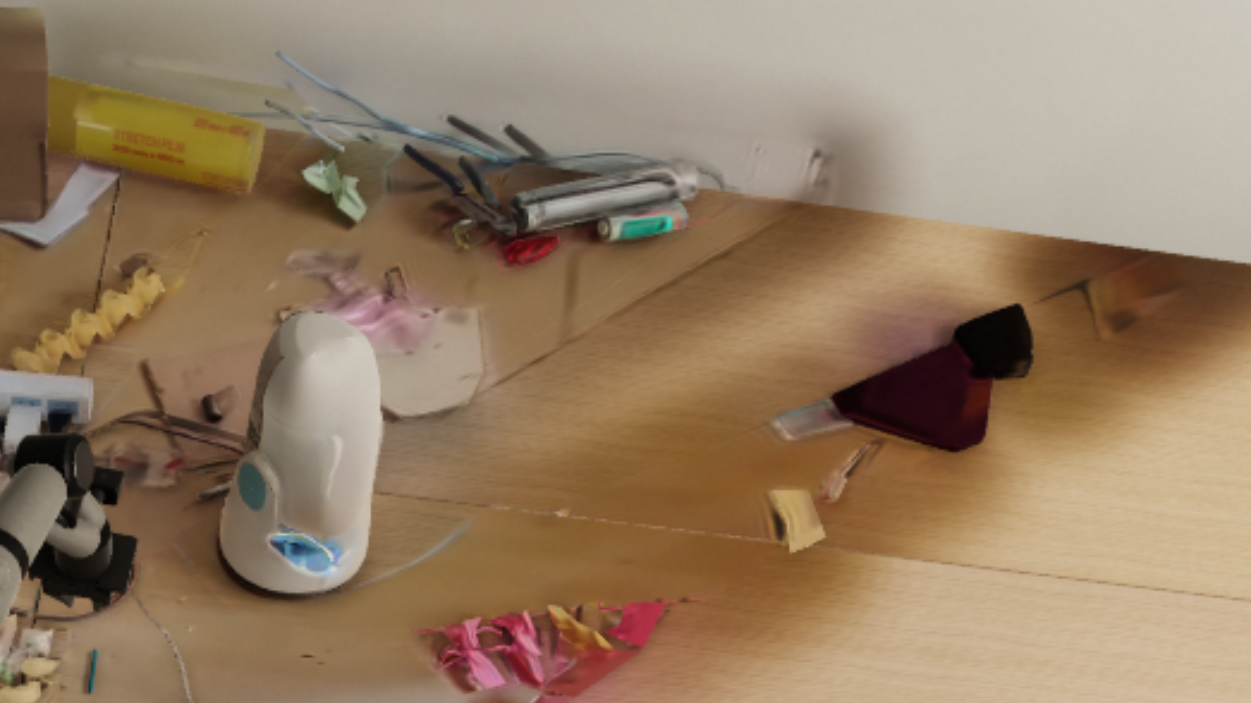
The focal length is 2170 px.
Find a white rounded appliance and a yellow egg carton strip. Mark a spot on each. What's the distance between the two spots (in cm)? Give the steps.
White rounded appliance: pixel (316, 405), depth ≈ 228.0 cm
Yellow egg carton strip: pixel (44, 362), depth ≈ 263.6 cm
Difference across the image ≈ 35.7 cm
Depth difference = 263.6 - 228.0 = 35.6 cm
Total distance = √(difference across the image² + depth difference²) = √(35.7² + 35.6²) = 50.4 cm
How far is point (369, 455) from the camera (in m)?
2.36
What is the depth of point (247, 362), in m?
2.71
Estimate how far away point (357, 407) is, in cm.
231.0
